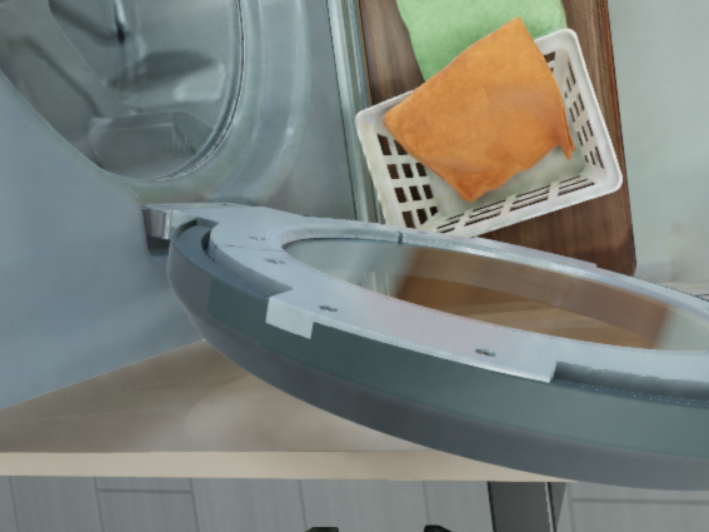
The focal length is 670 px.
Question: how far is the orange towel at 518,92 from the washing machine door at 377,299 in real life
[inches]
Answer: 10.4 in.

Question: Is the distance from the camera to the white basket at 563,167 smaller than the distance from the camera to the washing machine door at 377,299? (yes/no)
Answer: No.

Question: Estimate the real-world distance between pixel 595,487 and pixel 201,287. [inches]
Answer: 51.7 in.

Question: I want to know how far the orange towel at 518,92 is from the camera. [inches]
Answer: 15.7 in.

